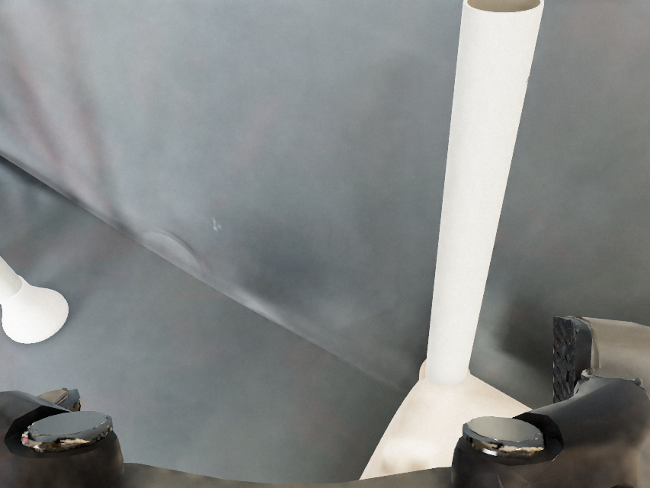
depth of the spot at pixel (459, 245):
0.224 m.
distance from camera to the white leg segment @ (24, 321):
0.522 m.
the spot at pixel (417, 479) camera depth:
0.051 m.
